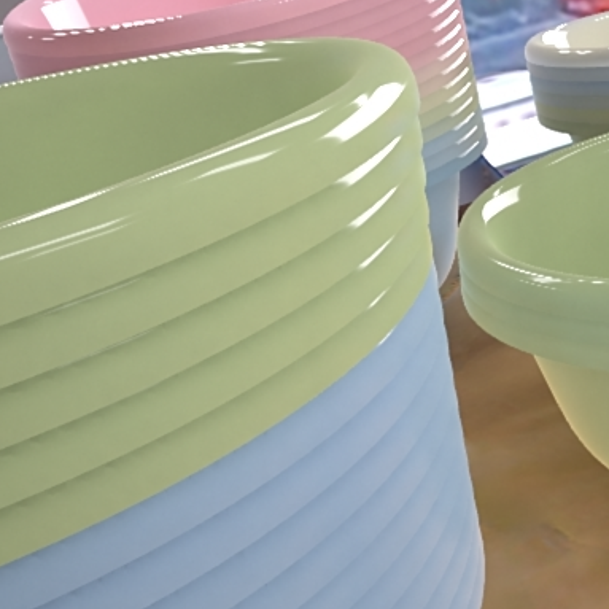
How far is the point at (180, 153) from me, looking through this camera?
(A) 24.2 cm (B) 95.2 cm (C) 12.2 cm (D) 47.9 cm
D
From the camera's point of view, which is nearer: the point at (158, 485) or the point at (385, 438)?
(A) the point at (158, 485) (B) the point at (385, 438)
A
Estimate, in the real 3D scene, the distance from the point at (180, 153) to the point at (412, 255).
(A) 19.8 cm (B) 4.3 cm (C) 9.2 cm
A
hey which is further back, the point at (223, 396) or the point at (412, 255)
(A) the point at (412, 255) (B) the point at (223, 396)
A
Depth estimate for the point at (64, 595), please.
(A) 49.5 cm (B) 221.4 cm (C) 23.4 cm (D) 104.7 cm
C
Depth reading at the point at (312, 557)?
(A) 27.3 cm (B) 19.2 cm
A
